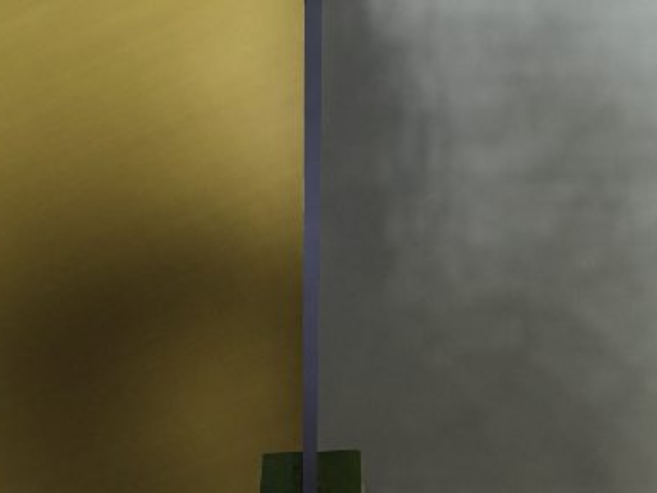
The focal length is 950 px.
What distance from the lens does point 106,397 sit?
12.65 inches

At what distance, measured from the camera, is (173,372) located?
0.318m

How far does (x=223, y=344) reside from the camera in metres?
0.314

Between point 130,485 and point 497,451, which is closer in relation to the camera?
point 497,451

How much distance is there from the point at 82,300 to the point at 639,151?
0.582 feet

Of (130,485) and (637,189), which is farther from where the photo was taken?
(130,485)

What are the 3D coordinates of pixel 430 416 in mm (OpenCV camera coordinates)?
(30, 51, 282)

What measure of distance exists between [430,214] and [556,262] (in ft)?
0.128

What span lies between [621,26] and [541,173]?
43 mm

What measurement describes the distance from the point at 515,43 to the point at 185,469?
0.607ft

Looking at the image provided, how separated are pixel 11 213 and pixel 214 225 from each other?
0.064m

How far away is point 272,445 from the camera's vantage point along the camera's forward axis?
32.7 centimetres

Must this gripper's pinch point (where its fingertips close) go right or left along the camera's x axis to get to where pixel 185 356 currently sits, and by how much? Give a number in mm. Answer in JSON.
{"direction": "left", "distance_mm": 45}

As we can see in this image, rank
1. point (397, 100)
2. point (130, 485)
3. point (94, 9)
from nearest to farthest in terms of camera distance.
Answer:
point (397, 100) < point (94, 9) < point (130, 485)

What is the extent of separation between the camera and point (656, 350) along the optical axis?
0.276m

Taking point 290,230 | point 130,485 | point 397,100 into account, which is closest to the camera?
point 397,100

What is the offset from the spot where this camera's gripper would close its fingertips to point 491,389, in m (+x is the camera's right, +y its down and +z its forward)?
(0.051, -0.002, 0.122)

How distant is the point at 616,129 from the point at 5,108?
7.01 inches

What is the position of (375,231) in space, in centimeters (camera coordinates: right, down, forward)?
(1.3, -0.4, 26.1)

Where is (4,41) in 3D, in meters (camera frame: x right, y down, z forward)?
(-0.096, -0.060, 0.280)

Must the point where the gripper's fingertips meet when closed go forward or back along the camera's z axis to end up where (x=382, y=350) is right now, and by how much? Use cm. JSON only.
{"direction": "forward", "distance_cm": 11.7}

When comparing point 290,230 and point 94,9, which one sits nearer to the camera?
point 94,9

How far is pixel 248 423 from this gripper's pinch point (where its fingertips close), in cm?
17.1

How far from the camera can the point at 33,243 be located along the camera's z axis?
302 millimetres

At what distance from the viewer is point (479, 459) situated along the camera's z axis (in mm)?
287

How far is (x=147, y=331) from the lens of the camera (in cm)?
31.2

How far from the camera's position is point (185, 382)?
319 mm
